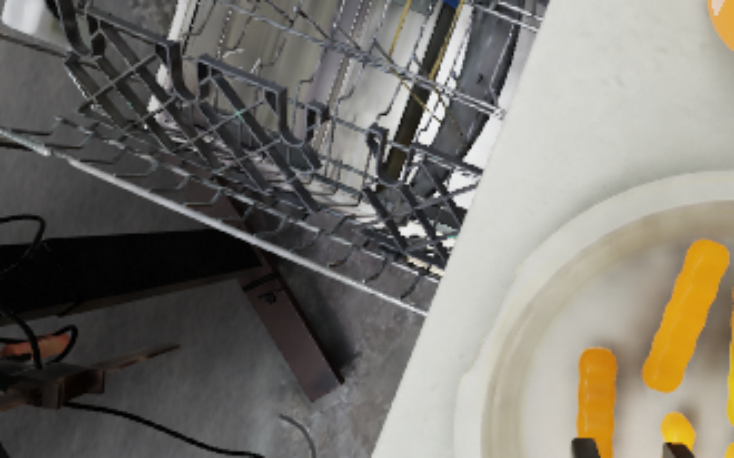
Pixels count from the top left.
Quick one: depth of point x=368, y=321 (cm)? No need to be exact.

~113 cm.

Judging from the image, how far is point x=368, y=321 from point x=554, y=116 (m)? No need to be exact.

~0.97 m.

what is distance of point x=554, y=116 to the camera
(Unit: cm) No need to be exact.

~19 cm.

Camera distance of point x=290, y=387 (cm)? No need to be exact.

~118 cm.

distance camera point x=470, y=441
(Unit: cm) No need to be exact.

~19 cm.

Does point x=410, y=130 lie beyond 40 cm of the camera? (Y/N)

Y.

